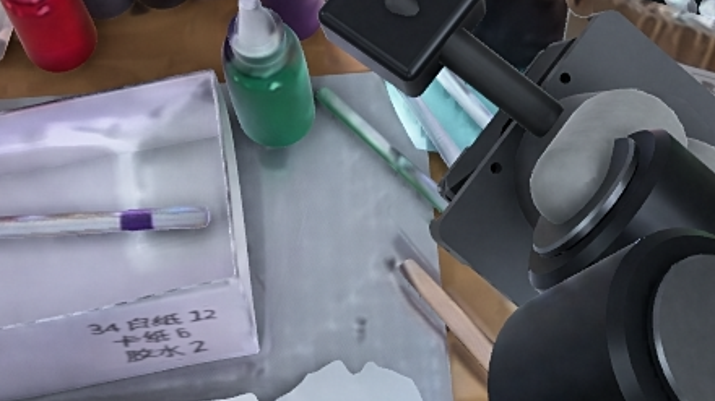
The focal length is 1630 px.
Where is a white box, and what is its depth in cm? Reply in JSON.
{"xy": [34, 161], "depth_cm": 75.8}
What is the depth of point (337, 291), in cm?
73.3
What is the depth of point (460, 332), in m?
0.720
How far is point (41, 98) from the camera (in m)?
0.788
